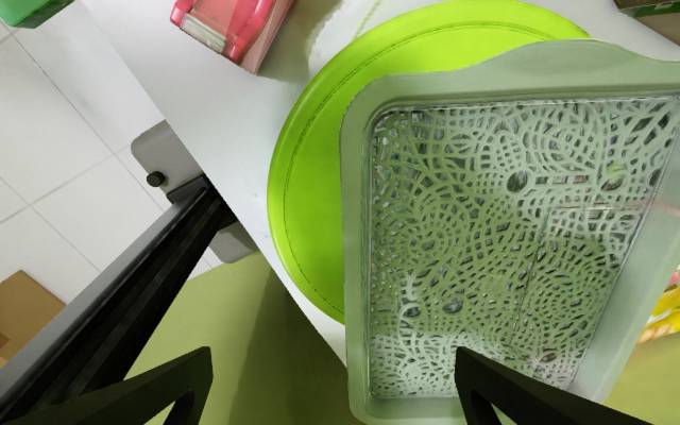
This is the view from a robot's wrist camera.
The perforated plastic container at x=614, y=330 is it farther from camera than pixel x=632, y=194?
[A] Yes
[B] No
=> A
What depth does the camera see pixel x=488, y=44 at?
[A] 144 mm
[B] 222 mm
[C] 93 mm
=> B
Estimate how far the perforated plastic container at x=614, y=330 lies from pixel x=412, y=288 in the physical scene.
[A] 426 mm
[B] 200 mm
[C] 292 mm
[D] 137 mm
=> D
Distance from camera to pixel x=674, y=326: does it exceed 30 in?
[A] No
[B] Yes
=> A
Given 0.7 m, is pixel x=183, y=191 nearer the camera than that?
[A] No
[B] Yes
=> A
